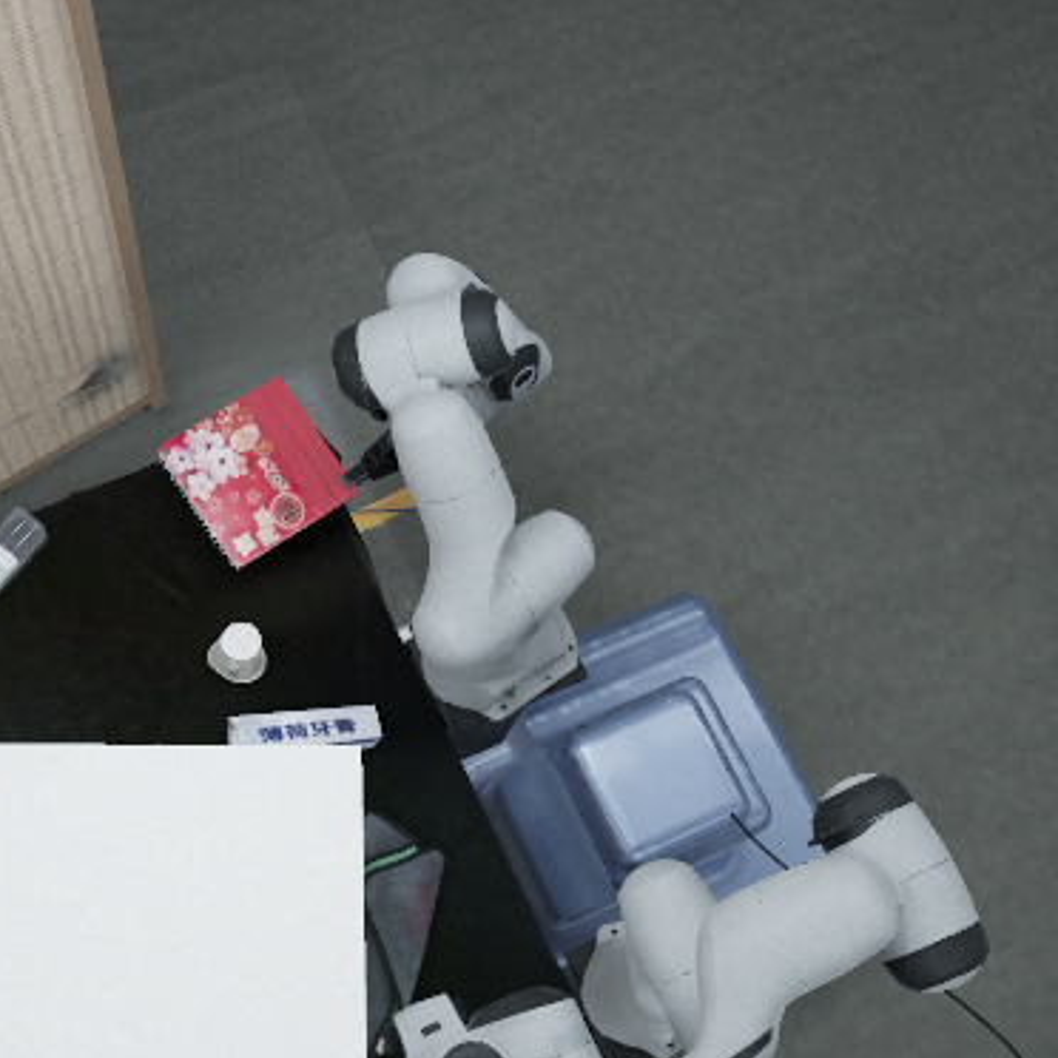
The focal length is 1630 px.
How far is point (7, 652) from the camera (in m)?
2.332
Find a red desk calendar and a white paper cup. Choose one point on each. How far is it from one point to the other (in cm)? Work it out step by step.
Red desk calendar: at (248, 450), depth ≈ 231.9 cm
White paper cup: at (246, 655), depth ≈ 227.5 cm
Difference across the image ≈ 28.7 cm
Depth difference = 231.9 − 227.5 = 4.4 cm
Straight-line distance = √(difference across the image² + depth difference²) = √(28.7² + 4.4²) = 29.0 cm
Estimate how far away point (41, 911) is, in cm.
166.3
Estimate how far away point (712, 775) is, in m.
2.284
